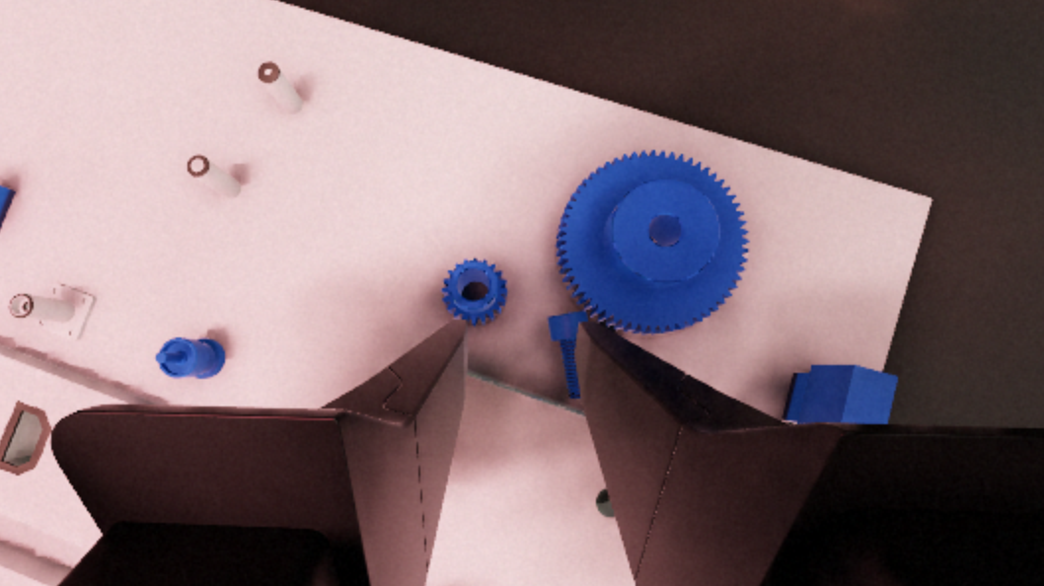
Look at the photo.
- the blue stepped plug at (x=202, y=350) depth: 0.146 meters
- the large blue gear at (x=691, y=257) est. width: 0.061 meters
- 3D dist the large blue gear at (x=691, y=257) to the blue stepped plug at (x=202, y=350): 0.162 meters
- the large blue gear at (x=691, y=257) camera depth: 0.133 meters
